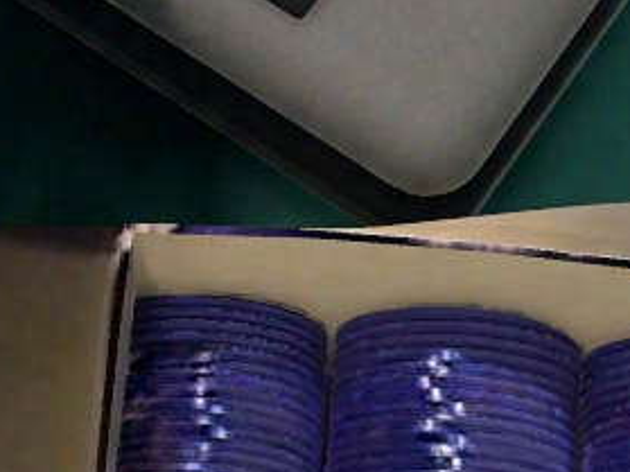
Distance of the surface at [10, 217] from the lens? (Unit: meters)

1.96

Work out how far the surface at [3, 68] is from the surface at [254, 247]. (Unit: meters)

0.46

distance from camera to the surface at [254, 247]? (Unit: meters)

1.59

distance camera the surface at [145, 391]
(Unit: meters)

1.64

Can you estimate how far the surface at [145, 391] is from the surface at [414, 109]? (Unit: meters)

0.28

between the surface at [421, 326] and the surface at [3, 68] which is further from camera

surface at [3, 68]

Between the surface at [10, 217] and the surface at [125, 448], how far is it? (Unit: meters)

0.36

